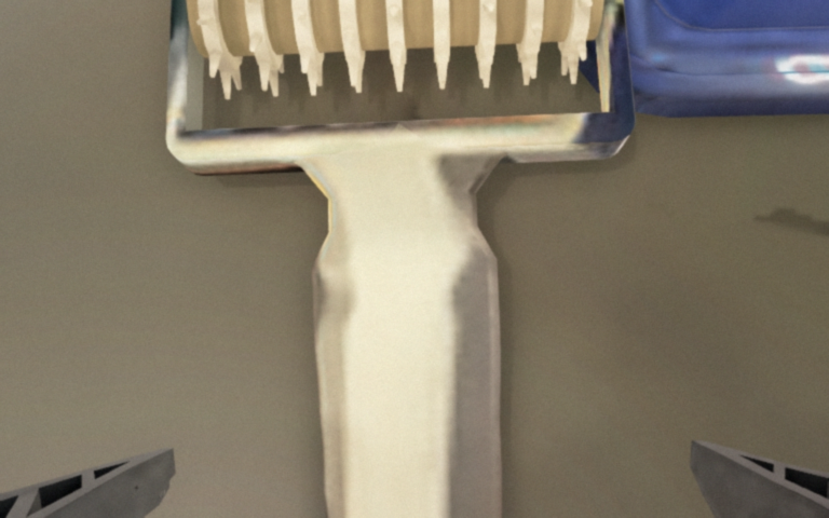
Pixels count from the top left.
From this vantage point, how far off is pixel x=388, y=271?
17.9cm.
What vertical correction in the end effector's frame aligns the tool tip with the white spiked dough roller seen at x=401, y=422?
2.0cm down.
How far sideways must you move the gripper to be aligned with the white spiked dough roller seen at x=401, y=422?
0.7cm to the left.
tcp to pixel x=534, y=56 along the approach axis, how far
9.5cm.
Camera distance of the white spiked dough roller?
17.8cm.
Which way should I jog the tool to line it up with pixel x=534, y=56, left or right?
Right.
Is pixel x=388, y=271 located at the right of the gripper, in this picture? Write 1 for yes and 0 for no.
0
